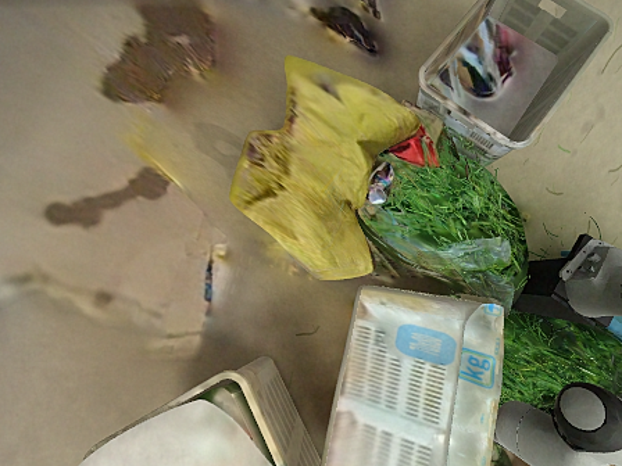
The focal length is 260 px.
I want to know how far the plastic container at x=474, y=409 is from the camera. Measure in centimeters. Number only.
52.5
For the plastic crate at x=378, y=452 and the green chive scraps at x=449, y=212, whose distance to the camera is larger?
green chive scraps
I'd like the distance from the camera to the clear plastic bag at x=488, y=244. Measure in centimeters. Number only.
68.2
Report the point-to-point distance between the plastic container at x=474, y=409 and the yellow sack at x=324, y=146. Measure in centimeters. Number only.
84.0
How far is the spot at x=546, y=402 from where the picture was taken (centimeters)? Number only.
79.9
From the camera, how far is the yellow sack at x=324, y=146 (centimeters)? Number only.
88.2
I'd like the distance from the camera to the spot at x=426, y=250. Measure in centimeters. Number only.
75.6
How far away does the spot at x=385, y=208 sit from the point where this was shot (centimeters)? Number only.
85.2
